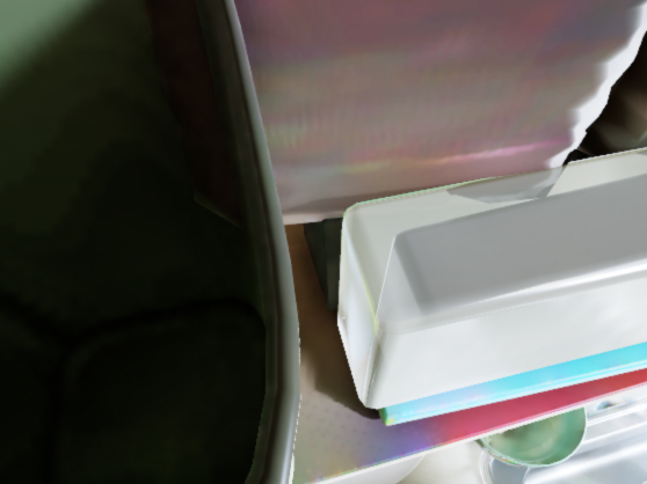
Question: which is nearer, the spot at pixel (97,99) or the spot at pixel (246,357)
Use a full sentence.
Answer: Of the spot at pixel (246,357) and the spot at pixel (97,99), the one nearer the lens is the spot at pixel (97,99).

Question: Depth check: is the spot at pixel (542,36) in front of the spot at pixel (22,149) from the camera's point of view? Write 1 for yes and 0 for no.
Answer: 1

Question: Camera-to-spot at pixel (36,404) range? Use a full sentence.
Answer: The photo places the spot at pixel (36,404) at a depth of 6.3 inches.

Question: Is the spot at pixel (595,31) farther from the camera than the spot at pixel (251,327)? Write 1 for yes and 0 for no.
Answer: 0

